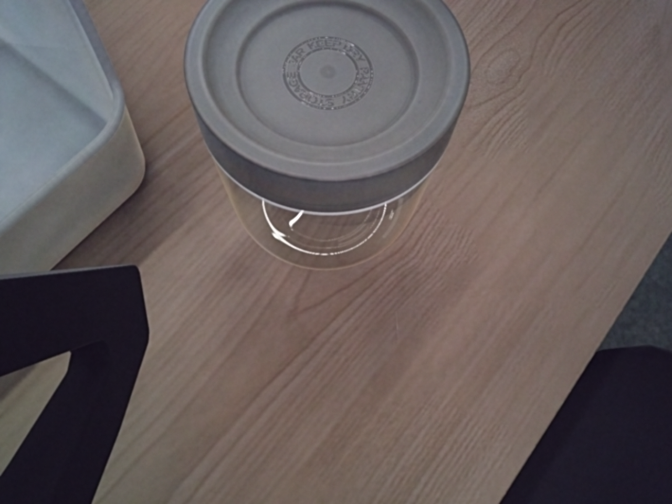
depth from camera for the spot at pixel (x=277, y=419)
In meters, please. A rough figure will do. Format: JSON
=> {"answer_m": 0.19}
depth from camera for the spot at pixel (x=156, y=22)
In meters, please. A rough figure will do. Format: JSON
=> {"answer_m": 0.25}
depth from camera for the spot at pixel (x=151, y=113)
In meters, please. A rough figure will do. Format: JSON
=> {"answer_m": 0.23}
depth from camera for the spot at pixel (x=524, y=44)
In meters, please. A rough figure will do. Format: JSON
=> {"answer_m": 0.25}
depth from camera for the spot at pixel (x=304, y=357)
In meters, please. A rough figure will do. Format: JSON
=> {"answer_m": 0.19}
